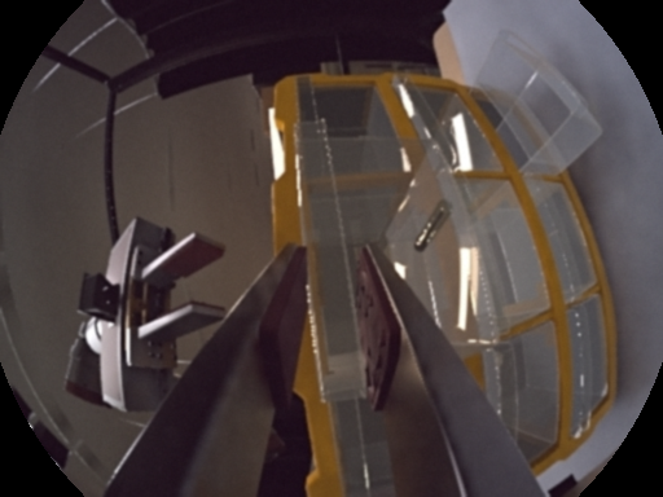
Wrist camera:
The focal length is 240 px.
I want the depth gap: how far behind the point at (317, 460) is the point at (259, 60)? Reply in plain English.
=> From the camera, the point at (259, 60) is more distant than the point at (317, 460) by 849 millimeters.
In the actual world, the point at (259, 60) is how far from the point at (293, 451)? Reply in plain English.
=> Straight-line distance, the point at (259, 60) to the point at (293, 451): 2217 millimeters.
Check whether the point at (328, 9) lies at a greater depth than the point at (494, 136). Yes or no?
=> yes
